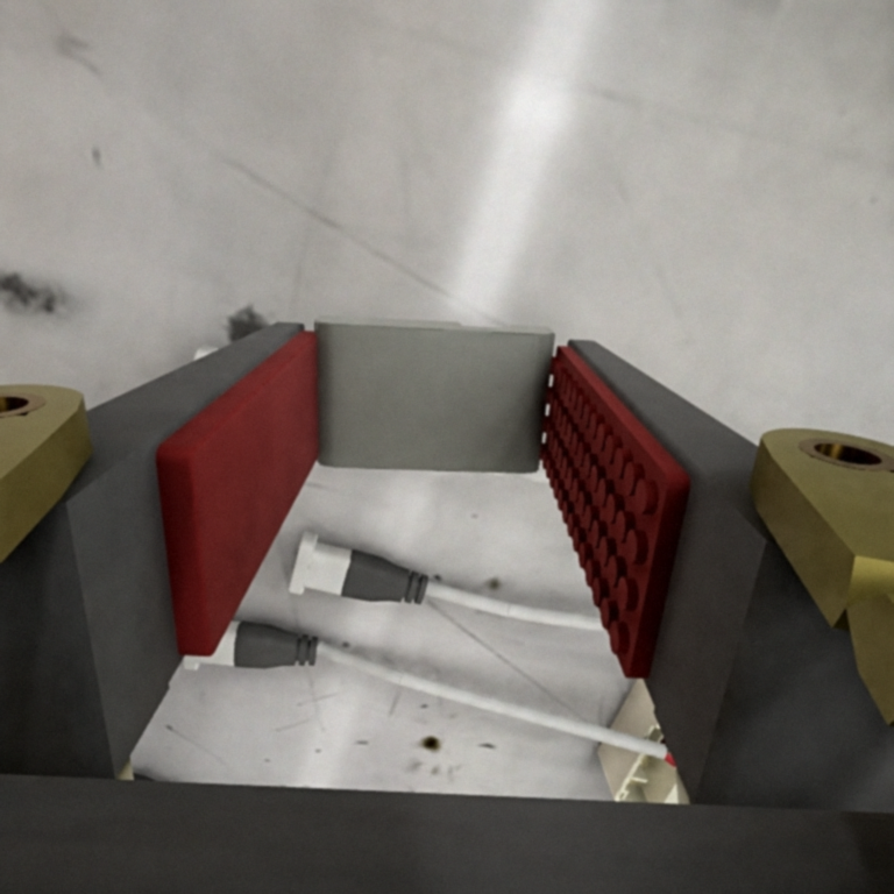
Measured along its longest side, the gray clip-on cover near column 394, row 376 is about 3.8 cm.
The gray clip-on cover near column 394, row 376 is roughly 2.5 cm across.
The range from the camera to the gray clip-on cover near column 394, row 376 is 10.1 cm.
